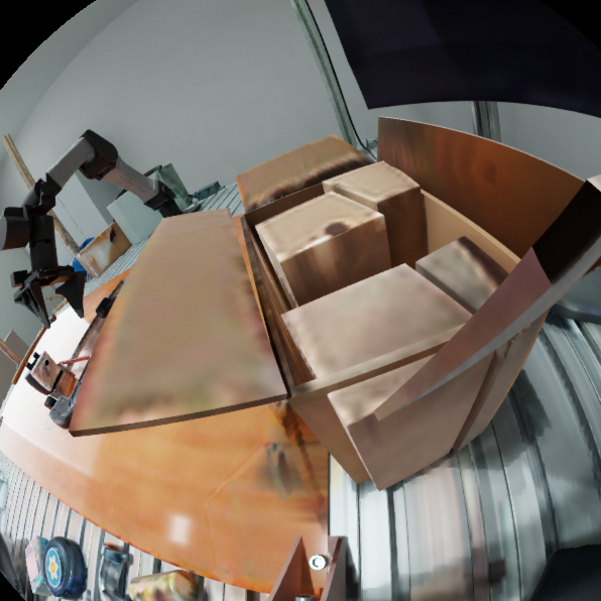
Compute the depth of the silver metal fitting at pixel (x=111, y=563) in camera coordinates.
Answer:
4.3 inches
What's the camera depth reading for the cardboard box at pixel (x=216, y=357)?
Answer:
2.6 inches
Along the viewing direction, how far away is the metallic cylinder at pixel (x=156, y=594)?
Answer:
3.3 inches
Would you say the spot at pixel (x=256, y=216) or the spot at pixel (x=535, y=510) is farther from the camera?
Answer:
the spot at pixel (x=256, y=216)
